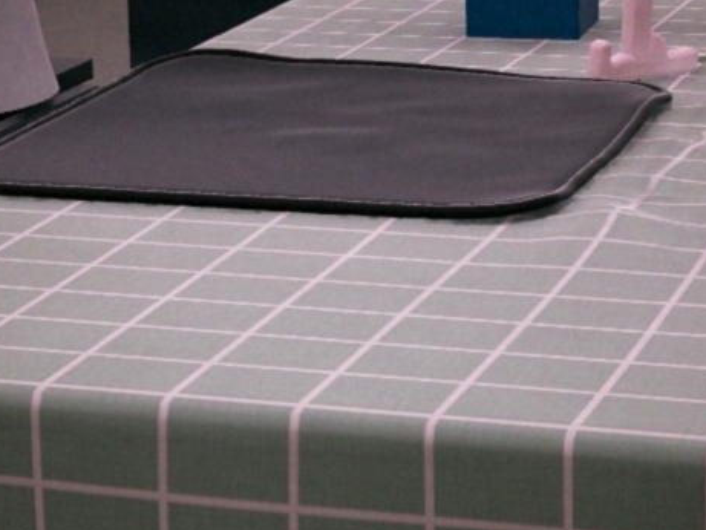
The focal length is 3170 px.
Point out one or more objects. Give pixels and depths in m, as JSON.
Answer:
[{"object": "black mat", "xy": [155, 155], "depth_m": 1.447}, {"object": "wire stand", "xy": [630, 65], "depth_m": 1.610}]

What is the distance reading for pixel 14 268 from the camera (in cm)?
127.4

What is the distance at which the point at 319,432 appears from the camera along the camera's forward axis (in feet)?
3.528

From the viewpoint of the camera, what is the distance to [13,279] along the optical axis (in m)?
1.257

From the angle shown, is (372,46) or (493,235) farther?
(372,46)

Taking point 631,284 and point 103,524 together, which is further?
point 631,284

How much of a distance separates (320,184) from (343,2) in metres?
0.498

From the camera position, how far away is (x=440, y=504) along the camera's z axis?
3.498ft

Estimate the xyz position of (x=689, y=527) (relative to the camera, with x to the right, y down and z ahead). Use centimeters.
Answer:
(11.0, 8.6, 103.8)

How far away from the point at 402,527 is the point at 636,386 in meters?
0.097

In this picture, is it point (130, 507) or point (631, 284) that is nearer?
point (130, 507)

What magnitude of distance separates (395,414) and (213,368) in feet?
0.285

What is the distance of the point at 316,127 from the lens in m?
1.496

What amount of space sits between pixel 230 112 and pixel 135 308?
338 mm

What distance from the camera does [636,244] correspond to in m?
1.283

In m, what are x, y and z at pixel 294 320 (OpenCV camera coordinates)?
(-0.022, 0.021, 1.189)

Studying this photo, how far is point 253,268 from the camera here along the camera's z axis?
126.6 cm

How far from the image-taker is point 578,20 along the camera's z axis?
1728mm
